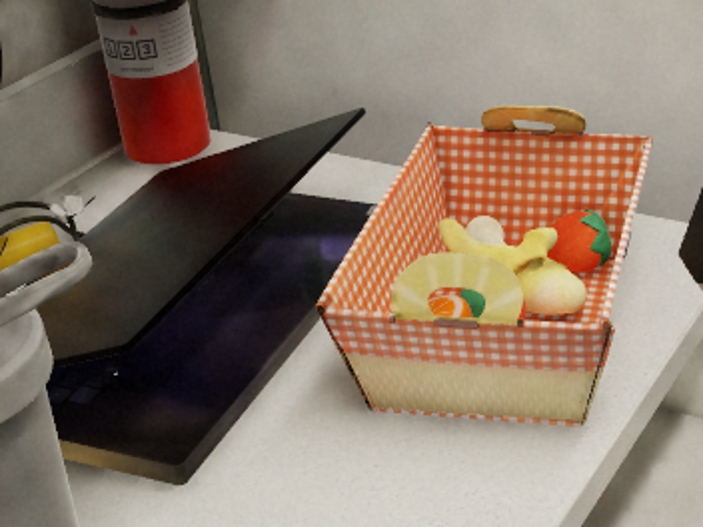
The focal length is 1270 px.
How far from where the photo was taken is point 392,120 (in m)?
1.24

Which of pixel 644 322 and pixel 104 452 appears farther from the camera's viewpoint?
pixel 644 322

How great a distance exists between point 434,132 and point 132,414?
0.33 meters

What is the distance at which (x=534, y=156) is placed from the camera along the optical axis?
98.4 centimetres

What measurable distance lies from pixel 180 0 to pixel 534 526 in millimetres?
627

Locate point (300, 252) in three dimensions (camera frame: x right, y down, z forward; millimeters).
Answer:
(-41, -9, 1016)

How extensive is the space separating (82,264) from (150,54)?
60.3cm

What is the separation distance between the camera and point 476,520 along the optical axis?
0.76 metres

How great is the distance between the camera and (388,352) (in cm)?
80.7

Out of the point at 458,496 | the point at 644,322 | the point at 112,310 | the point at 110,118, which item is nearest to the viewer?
the point at 458,496

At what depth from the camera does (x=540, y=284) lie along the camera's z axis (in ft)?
2.98

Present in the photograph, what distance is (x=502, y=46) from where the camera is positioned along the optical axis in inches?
44.61

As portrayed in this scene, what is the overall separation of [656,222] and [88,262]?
0.58 meters

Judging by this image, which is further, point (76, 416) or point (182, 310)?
point (182, 310)

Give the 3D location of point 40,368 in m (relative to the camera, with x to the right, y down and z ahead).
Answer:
(-0.150, 0.051, 0.620)

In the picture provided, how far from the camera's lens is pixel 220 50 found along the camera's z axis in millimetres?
1317

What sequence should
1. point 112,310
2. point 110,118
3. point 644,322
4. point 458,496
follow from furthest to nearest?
point 110,118 → point 644,322 → point 112,310 → point 458,496

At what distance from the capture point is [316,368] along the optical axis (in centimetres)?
90.8

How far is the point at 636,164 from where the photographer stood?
0.96 m

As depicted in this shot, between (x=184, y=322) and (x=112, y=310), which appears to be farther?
(x=184, y=322)

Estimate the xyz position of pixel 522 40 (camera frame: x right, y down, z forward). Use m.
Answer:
(0.151, -0.197, 1.119)

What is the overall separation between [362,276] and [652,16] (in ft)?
1.22

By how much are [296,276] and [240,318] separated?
0.07 metres
